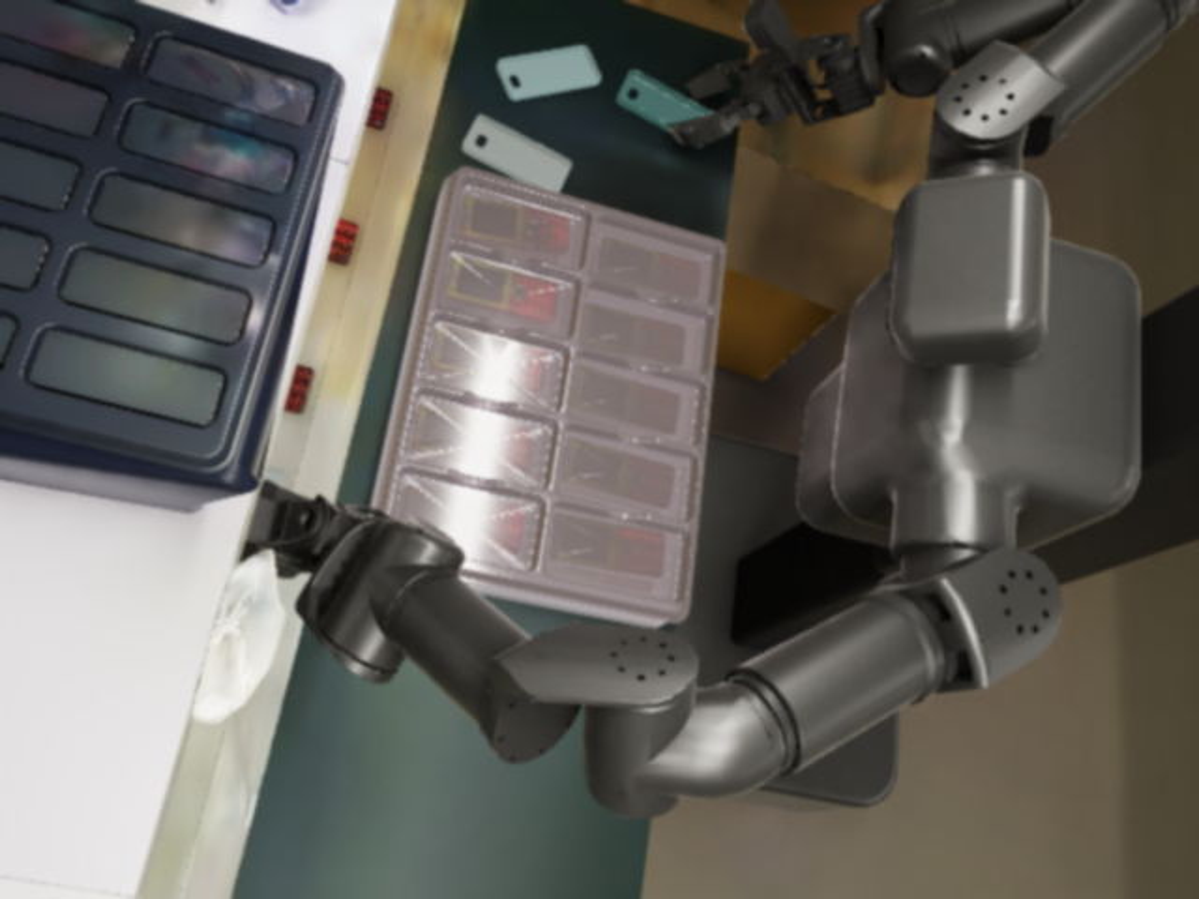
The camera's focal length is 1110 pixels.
The distance from the camera to the plastic tray at x=542, y=311 is 131 cm.
The white crumpled bag at x=242, y=650 sits 76 cm from the camera.
In this image, the depth of the teal phone case at x=656, y=94 is roughly 155 cm.
The object referred to as the white crumpled bag at x=242, y=650 is roughly 12 cm long.
